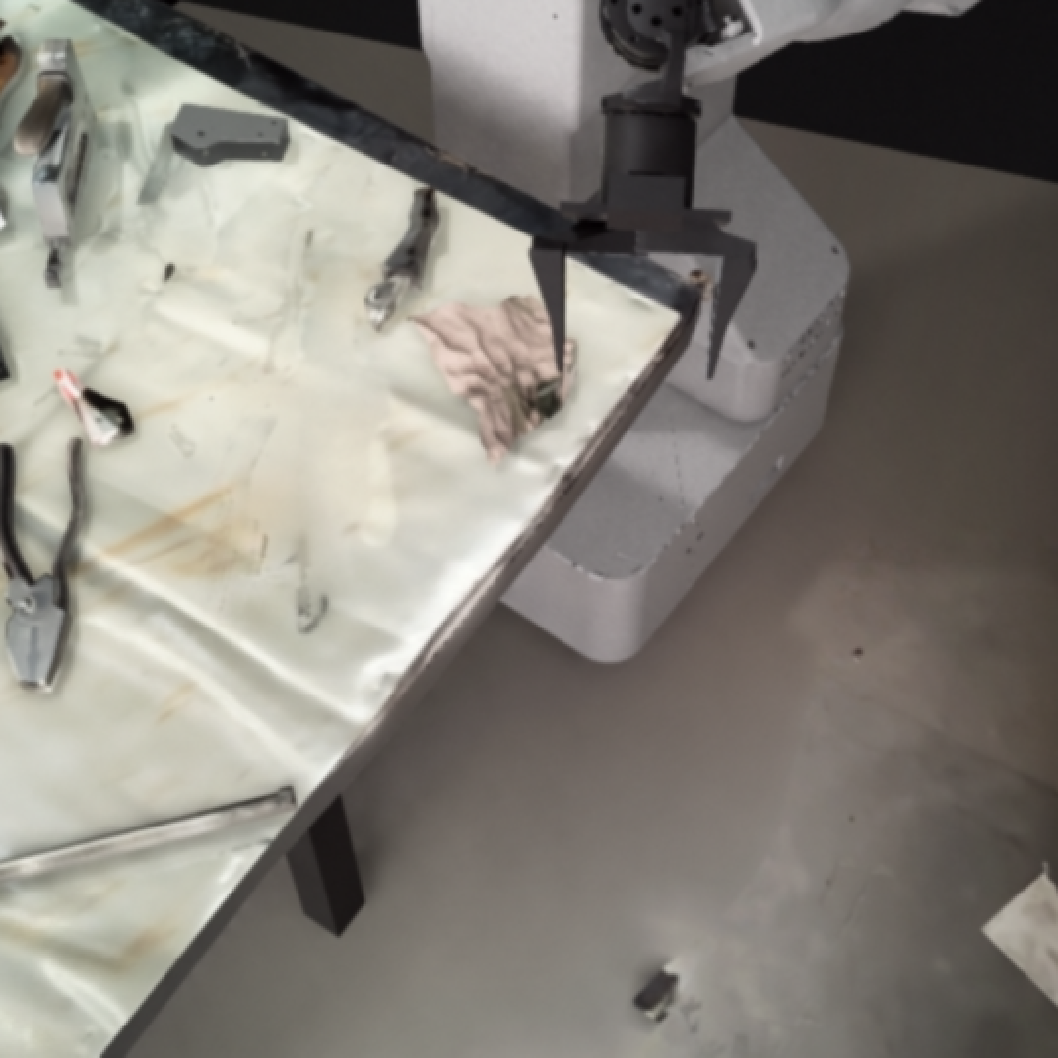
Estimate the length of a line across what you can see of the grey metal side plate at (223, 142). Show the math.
True size: about 9.9 cm
Edge pixels: (169, 131), (287, 149)
Apparent size = sqrt((287 - 169)^2 + (149 - 131)^2) = 119 px
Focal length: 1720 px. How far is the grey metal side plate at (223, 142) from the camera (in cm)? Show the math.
Distance from the camera = focal length * true size / apparent size = 1720 * 9.9 / 119 = 143.1 cm
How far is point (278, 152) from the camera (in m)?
1.48
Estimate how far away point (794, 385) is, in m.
2.06
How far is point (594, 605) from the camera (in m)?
1.96
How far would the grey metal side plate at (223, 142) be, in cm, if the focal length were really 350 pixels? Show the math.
Distance from the camera = focal length * true size / apparent size = 350 * 9.9 / 119 = 29.1 cm
